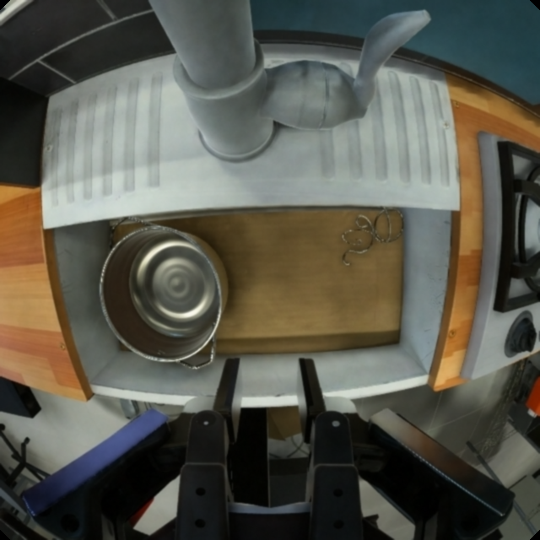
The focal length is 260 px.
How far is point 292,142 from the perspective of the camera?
14.4 cm

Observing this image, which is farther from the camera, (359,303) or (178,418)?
(359,303)

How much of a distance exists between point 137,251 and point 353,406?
247 mm

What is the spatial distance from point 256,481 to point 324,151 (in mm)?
426

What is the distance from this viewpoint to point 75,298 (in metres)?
0.193

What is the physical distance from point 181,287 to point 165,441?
0.689 feet

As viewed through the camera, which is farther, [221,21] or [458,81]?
[458,81]

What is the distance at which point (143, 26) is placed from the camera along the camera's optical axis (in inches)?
3.52

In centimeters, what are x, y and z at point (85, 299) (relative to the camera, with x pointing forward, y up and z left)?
(20.8, -3.0, 18.2)

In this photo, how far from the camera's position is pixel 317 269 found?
25.5 cm

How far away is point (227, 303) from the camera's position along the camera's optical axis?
0.868ft

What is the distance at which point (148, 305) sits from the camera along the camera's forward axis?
26.6cm

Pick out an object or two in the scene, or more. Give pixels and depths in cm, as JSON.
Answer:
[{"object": "silver metal pot", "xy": [182, 295], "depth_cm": 26.5}, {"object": "gray faucet lever", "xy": [295, 87], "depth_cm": 8.2}]

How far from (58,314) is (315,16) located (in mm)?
264

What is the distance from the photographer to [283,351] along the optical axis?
0.265 metres

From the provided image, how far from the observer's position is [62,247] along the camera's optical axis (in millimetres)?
177

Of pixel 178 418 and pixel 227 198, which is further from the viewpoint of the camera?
pixel 227 198

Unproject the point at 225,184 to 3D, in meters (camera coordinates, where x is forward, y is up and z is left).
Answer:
(0.149, 0.052, 0.027)
